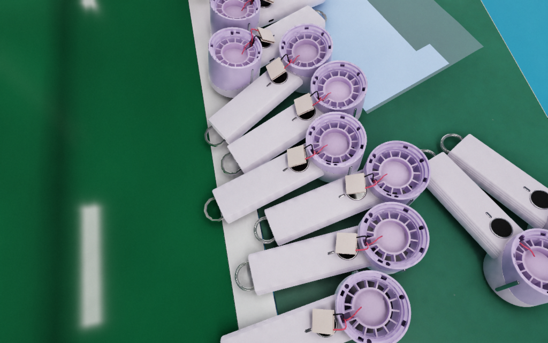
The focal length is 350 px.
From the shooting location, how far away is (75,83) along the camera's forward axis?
18.25 inches

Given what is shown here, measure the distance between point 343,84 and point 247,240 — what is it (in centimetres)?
21.4

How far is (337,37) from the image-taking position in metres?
0.493

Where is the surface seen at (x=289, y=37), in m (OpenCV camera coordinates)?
(0.019, -0.164, 0.426)

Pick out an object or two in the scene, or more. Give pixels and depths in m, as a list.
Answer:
- handheld fan (360,189): 0.352 m

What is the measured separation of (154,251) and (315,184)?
197 mm

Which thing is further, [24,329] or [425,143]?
[425,143]

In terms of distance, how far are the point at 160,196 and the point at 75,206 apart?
9.8 cm

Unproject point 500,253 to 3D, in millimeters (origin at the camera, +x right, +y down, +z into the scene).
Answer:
(226, 82, 347)

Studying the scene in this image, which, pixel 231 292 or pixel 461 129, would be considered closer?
pixel 231 292

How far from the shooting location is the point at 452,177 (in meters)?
0.386

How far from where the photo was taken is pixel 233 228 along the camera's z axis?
39.1 centimetres

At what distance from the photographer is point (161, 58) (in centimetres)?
48.0

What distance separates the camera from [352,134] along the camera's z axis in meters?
0.378

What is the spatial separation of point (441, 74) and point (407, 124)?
0.315 ft

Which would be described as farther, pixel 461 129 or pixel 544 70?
pixel 544 70

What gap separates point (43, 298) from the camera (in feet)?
1.192

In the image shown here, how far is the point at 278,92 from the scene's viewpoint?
1.370ft
